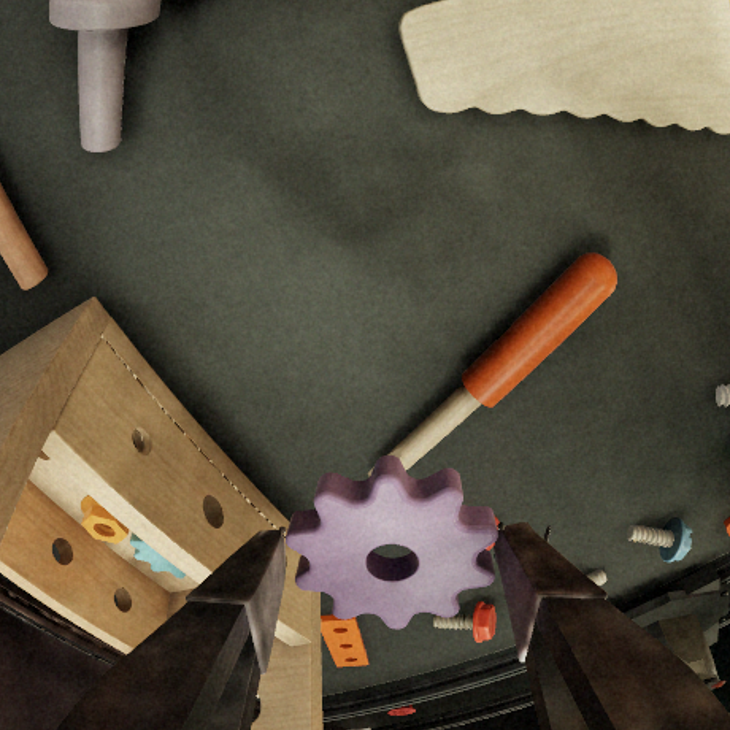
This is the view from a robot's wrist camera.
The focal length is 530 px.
please estimate depth for the toy saw at x=664, y=59
(Unit: m)
Answer: 0.141 metres
How far back from the orange handled screwdriver at x=476, y=378 is the spot at pixel x=624, y=597 along the optical axis? (Unit: m)
Answer: 0.197 metres
What's the depth to the grey nail at x=100, y=18? (Unit: m)
Answer: 0.108 metres
what is distance between the toy saw at x=664, y=59 and the spot at pixel x=181, y=341
(Unit: m)
Answer: 0.218 metres
